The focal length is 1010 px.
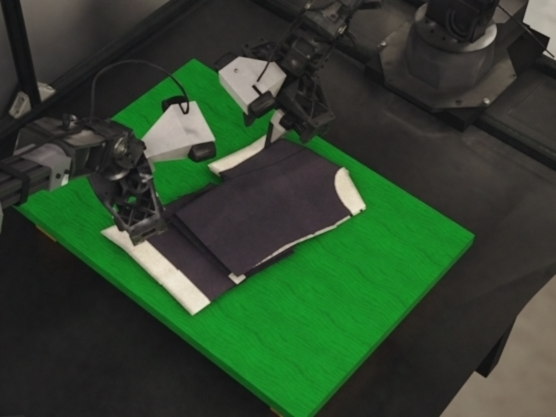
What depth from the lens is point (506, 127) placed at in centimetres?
152.9

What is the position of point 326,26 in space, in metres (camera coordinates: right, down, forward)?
(0.058, -0.217, 1.203)

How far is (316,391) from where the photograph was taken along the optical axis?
1.167 meters

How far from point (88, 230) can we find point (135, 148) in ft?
0.751

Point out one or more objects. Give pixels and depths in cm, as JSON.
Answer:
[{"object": "garment", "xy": [288, 189], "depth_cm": 134.3}]

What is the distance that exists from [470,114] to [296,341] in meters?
0.492

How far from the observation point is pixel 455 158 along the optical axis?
1.508m

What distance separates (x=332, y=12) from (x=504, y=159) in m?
0.445

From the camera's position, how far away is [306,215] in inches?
51.77

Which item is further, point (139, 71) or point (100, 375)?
point (139, 71)

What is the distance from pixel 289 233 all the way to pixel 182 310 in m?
0.169

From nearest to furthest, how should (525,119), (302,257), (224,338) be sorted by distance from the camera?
(224,338) → (302,257) → (525,119)

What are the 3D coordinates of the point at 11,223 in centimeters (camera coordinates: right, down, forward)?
(-36.7, 2.1, 139.2)

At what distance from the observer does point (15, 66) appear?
1.451 m

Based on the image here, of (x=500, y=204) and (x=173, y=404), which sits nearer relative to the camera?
(x=173, y=404)

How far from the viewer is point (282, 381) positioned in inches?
46.20

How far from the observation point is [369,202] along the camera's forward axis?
1.352 m

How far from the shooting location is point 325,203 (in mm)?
1335
